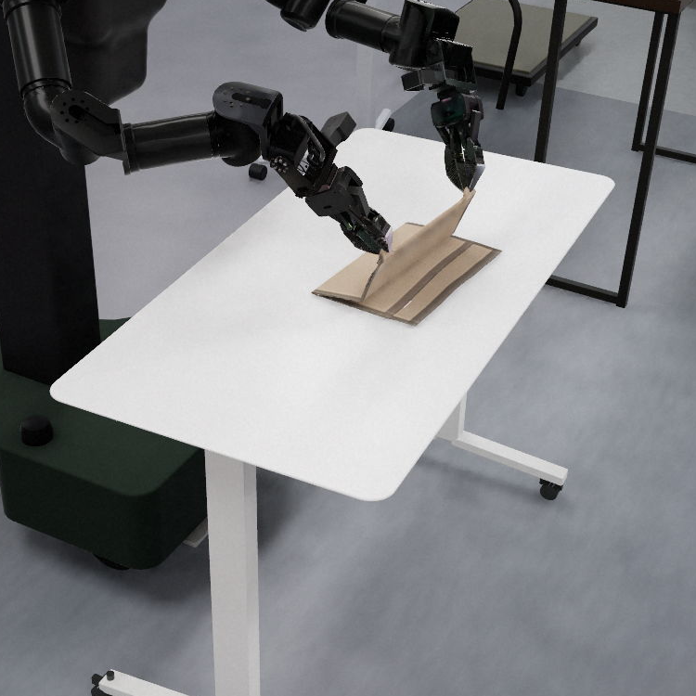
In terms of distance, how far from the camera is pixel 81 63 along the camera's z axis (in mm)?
2369

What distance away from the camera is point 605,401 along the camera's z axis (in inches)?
136.71

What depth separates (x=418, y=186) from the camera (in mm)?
2714

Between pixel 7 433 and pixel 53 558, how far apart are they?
0.325 m

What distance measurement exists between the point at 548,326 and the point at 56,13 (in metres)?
2.018

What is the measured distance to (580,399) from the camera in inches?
136.80

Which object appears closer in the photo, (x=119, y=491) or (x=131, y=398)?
(x=131, y=398)

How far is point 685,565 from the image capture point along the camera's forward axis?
2.947 meters

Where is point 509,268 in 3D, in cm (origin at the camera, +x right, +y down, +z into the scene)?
(29.6, -14.6, 242.9)

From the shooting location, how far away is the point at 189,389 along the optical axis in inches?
81.77

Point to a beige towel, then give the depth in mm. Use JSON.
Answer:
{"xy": [416, 253], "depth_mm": 2385}

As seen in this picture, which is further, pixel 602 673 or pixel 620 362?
pixel 620 362

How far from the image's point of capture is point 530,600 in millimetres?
2829

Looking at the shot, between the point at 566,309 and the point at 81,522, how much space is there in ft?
5.702

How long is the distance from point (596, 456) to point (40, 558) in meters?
1.366

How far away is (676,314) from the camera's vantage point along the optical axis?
386.3 cm

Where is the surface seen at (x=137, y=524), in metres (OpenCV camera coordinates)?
(-0.420, 0.353, 2.609)

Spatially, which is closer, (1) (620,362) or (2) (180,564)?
(2) (180,564)
